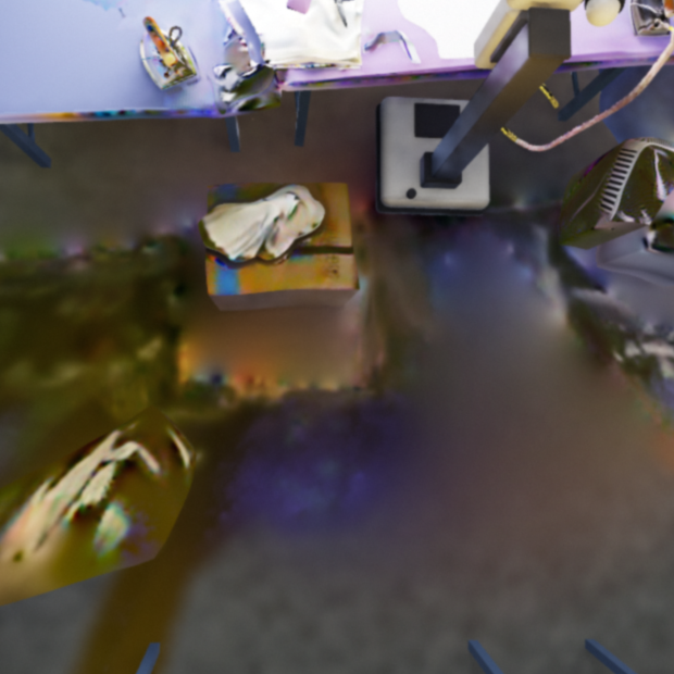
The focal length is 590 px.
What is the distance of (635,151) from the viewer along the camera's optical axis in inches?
91.19

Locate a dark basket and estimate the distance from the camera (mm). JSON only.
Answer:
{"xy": [624, 197], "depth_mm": 2336}

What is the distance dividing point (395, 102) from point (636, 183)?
3.343ft

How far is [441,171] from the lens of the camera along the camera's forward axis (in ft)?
7.719

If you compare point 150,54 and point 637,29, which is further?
point 637,29

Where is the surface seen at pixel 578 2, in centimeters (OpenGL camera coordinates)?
(62.0, 86.1, -152.5)

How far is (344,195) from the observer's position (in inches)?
84.75

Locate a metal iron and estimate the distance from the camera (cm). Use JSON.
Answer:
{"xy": [165, 63], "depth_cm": 181.7}

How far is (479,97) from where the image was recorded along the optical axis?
6.145ft

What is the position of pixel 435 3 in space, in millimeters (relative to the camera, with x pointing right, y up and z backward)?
(330, 1127, -2001)

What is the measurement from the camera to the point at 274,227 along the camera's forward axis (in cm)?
206.9

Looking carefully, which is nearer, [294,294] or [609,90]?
[294,294]

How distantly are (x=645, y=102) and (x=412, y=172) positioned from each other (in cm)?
106.5

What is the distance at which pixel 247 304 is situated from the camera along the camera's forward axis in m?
2.427

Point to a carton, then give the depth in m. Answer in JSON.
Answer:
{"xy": [319, 278], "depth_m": 2.126}

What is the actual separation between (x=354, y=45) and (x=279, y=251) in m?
0.724

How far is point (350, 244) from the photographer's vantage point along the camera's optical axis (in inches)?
84.66

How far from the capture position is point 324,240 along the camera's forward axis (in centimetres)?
213.4

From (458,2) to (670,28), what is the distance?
0.715m

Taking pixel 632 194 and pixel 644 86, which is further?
pixel 632 194
